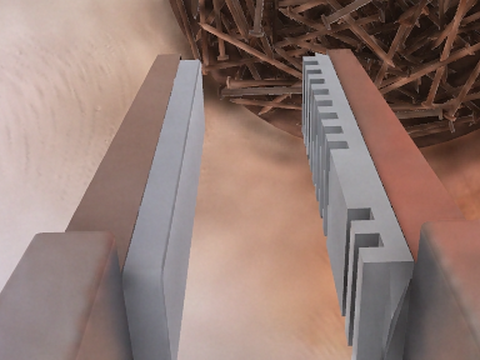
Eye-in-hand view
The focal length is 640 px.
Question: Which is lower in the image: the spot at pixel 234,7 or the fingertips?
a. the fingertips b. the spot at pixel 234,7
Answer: a

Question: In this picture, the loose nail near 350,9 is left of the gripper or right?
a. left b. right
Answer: b

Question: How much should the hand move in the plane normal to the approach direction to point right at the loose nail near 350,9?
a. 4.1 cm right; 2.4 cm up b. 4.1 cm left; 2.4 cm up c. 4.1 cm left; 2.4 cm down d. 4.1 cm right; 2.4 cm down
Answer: d

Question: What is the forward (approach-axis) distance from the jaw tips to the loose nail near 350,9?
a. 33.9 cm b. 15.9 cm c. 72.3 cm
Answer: b

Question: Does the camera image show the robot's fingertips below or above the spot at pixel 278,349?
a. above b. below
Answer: a

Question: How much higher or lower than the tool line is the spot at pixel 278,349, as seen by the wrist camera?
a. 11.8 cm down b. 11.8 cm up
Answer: a

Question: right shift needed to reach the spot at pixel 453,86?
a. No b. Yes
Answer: b

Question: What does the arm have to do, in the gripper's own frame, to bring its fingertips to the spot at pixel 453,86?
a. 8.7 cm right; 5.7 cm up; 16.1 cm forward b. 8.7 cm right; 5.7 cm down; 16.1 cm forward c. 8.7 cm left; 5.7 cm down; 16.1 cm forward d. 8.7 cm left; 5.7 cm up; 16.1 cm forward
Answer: b

